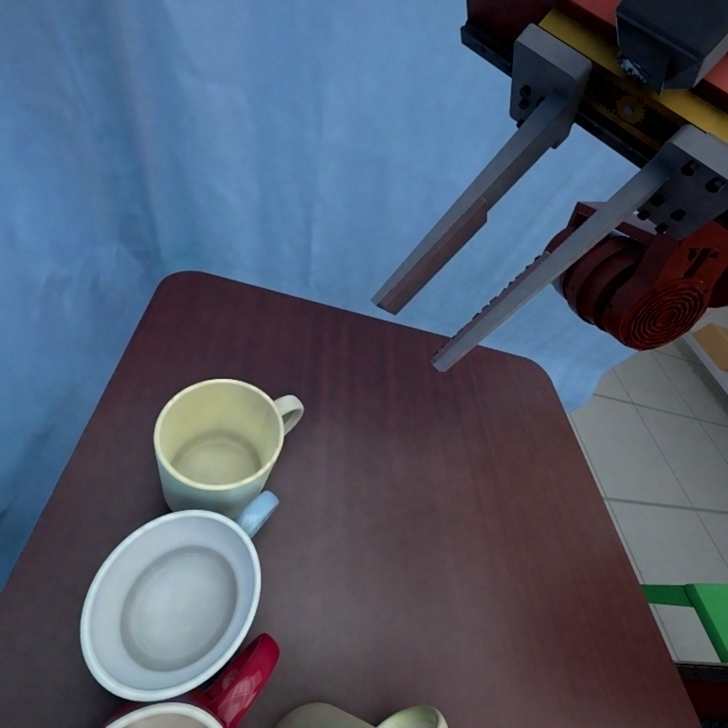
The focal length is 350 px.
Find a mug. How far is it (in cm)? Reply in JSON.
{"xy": [206, 454], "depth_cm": 30.6}
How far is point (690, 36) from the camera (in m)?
0.075
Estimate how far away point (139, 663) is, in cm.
21.6
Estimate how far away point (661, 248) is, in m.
0.225
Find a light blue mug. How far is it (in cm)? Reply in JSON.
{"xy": [173, 604], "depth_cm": 24.0}
